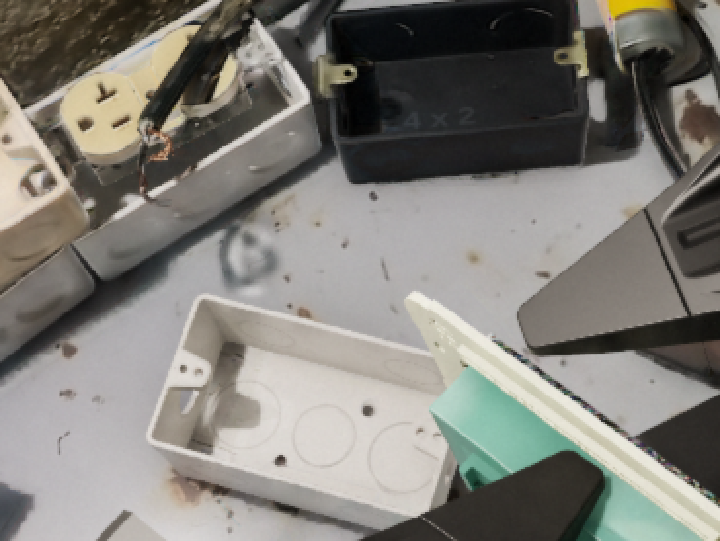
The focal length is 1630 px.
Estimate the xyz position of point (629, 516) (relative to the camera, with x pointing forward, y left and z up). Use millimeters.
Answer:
(333, -55, -50)

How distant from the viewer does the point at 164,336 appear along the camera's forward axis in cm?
64.9

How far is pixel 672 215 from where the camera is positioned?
0.327 meters

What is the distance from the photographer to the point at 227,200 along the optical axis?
2.150 feet

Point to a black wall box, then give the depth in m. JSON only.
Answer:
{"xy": [521, 106], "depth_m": 0.664}

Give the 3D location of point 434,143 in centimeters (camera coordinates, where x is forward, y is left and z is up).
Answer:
(62.8, -2.9, 4.9)

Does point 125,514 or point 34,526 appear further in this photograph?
point 34,526

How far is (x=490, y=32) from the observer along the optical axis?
25.86 inches

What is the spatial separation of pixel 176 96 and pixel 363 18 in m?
0.089

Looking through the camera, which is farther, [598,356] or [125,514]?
[598,356]

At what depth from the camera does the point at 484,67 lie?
26.45 inches

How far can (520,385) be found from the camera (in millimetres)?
348

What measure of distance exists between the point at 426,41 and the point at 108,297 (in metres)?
0.164

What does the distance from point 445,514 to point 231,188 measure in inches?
13.18

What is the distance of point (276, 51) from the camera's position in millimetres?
632

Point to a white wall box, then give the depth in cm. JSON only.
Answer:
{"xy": [239, 413], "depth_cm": 63.0}

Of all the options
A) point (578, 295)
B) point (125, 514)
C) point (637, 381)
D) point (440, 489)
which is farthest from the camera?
point (637, 381)

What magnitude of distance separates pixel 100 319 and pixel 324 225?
0.317 feet

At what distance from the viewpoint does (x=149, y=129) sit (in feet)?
1.908
